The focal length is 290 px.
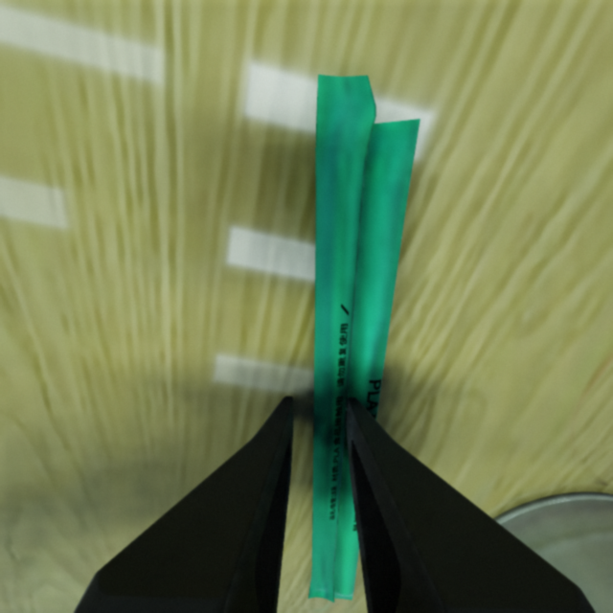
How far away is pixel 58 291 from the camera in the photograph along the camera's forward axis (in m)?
0.094

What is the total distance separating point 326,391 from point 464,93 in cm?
9.5

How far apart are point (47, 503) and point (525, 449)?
0.716 feet

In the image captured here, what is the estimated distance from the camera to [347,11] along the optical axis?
6.7cm

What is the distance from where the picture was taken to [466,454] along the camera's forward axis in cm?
12.9

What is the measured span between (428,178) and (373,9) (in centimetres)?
4.0

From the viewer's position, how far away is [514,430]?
0.404 feet

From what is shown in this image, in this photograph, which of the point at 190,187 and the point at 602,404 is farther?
the point at 602,404

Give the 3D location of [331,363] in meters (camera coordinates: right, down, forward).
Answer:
(0.009, 0.019, 0.100)

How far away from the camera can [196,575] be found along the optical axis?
0.129ft

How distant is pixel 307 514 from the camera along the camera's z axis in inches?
5.69

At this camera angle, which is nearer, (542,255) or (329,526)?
(542,255)

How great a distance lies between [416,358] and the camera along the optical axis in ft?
0.351

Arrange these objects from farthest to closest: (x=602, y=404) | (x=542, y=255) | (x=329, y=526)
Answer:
(x=329, y=526) → (x=602, y=404) → (x=542, y=255)

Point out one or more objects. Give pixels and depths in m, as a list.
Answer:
- green straw (339, 228): 0.082 m

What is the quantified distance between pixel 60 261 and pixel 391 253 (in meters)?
0.099

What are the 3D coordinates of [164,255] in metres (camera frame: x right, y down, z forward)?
(-0.043, -0.016, 0.089)

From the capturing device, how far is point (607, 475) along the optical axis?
0.447ft
